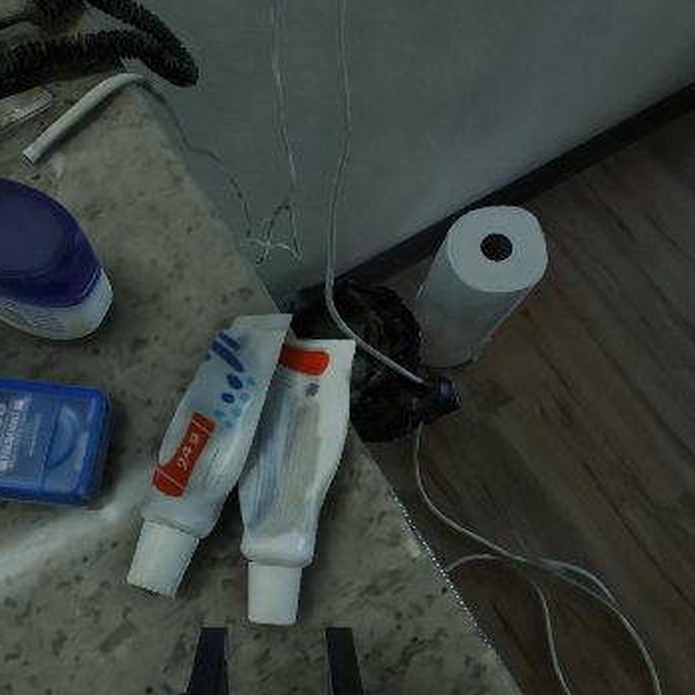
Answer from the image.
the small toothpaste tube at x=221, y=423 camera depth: 22 centimeters
